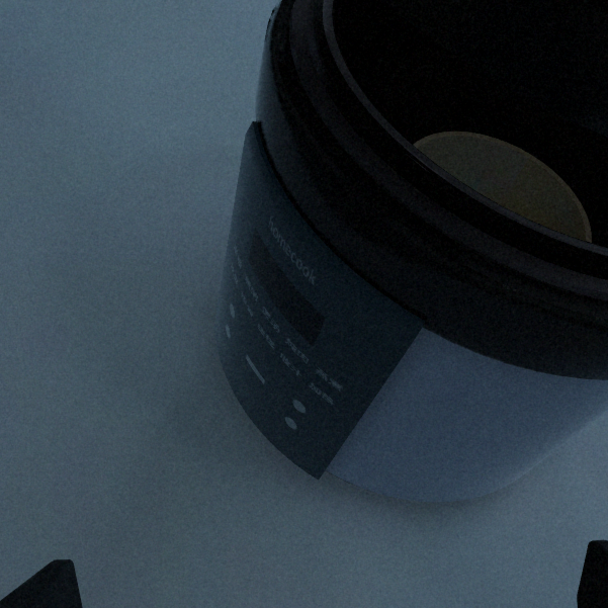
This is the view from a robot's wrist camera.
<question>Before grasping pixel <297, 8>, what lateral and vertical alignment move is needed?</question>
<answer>0.5 centimeters to the left / 9.2 centimeters up</answer>
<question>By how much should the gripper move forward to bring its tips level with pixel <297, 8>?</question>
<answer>21.8 centimeters</answer>
